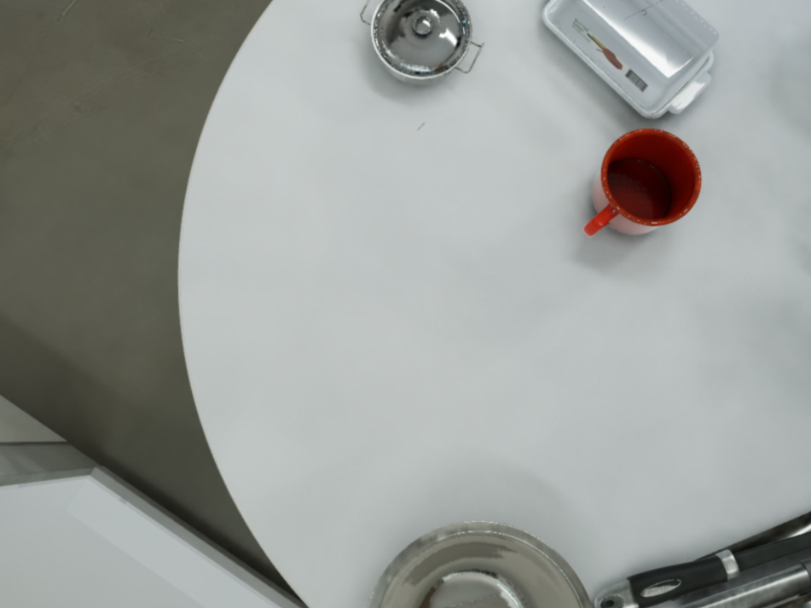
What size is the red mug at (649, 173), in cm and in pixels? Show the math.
Real size ≈ 10.7 cm
Opposite edges: (635, 234), (660, 129)
Size in pixels = √((660 − 635)² + (234 − 129)²) = 108 px
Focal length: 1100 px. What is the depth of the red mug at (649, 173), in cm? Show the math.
Distance from the camera = focal length × real size / size in pixels = 1100 × 10.7 / 108 = 109.0 cm
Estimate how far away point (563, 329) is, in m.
1.060
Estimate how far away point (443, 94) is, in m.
1.106
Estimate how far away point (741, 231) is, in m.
1.082
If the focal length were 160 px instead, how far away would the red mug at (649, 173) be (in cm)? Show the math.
Distance from the camera = focal length × real size / size in pixels = 160 × 10.7 / 108 = 15.9 cm
